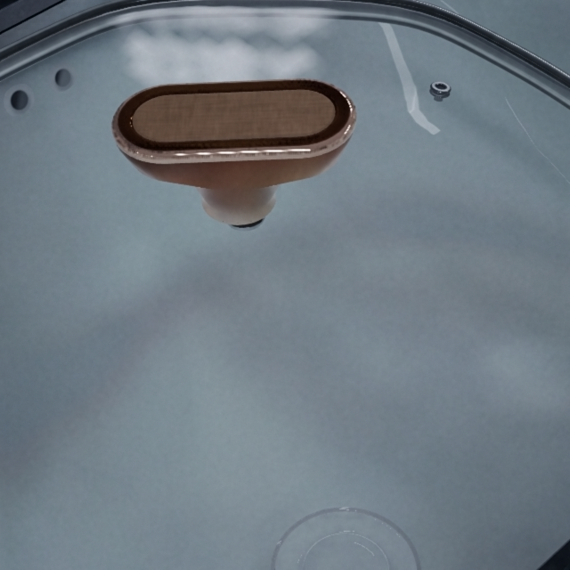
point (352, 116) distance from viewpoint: 0.454 meters
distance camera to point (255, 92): 0.464 meters
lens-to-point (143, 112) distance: 0.459 meters
